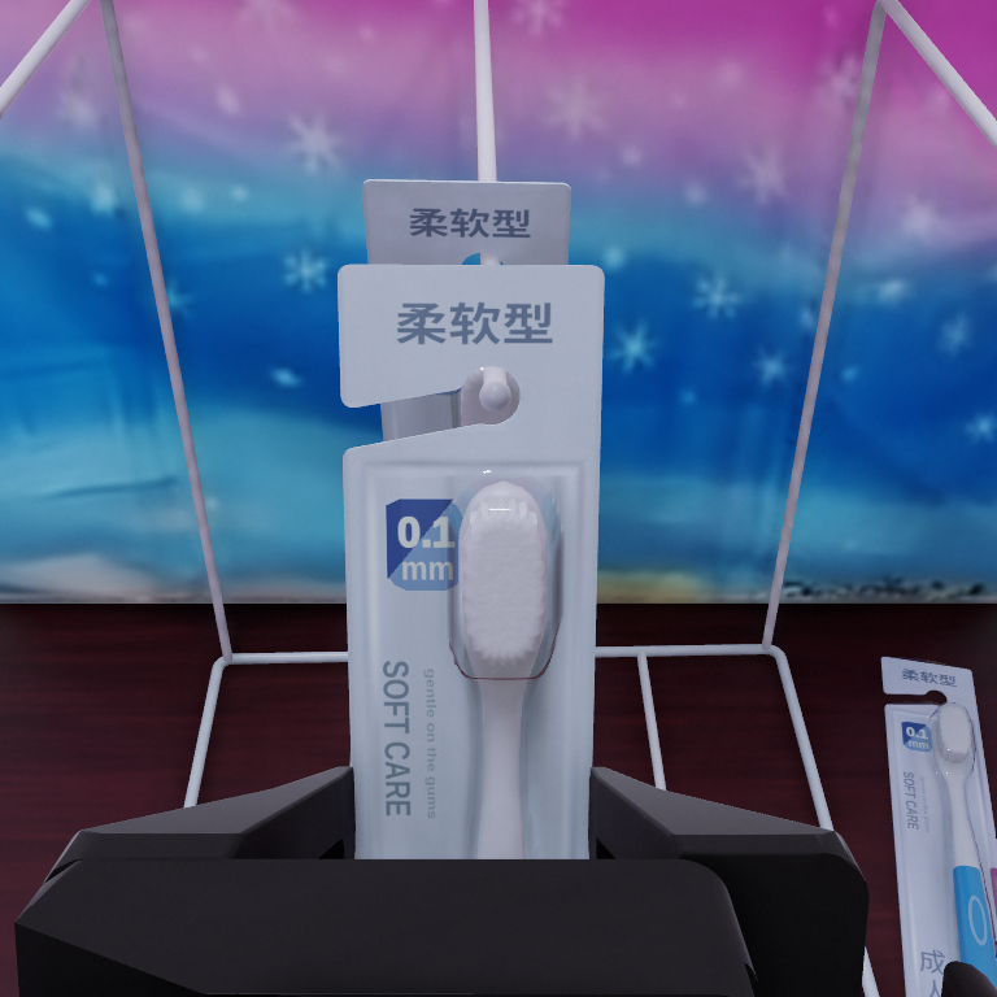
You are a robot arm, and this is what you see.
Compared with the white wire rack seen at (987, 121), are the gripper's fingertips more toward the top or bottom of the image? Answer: Bottom.
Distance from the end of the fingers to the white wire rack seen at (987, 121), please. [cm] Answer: 20.5 centimeters.
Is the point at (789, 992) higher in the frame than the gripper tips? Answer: No.
